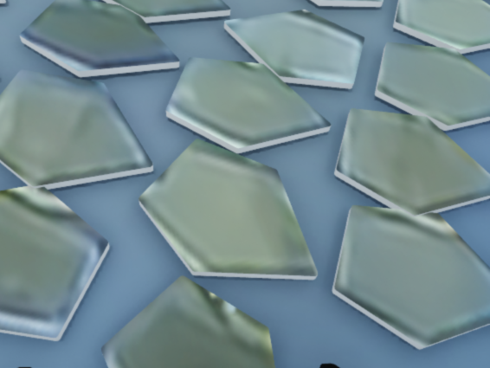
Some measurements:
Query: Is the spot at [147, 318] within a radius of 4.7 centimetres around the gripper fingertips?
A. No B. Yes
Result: B.
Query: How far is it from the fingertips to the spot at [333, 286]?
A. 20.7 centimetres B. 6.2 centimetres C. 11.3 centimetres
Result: B.
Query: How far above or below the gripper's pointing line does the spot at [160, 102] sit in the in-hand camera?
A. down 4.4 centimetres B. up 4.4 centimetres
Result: B.
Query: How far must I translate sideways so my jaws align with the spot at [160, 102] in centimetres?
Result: left 0.7 centimetres
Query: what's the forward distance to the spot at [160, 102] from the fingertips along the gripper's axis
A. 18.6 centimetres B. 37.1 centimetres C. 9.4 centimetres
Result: C.
